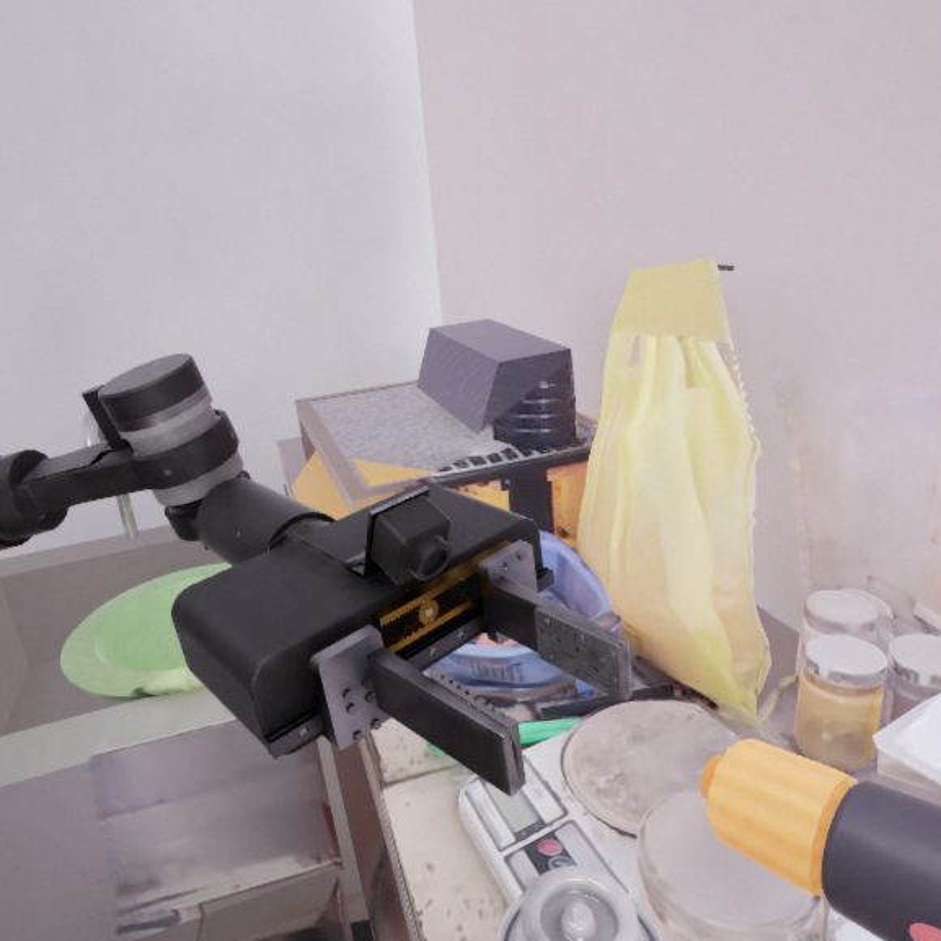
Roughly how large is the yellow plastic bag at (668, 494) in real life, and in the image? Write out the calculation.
Actual size ≈ 39.4 cm
Edge pixels: (657, 266), (677, 679)
Size in the image = √((677 - 657)² + (679 - 266)²) = 413 px
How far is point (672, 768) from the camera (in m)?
0.51
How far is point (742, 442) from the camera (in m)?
0.60
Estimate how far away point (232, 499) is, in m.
0.38
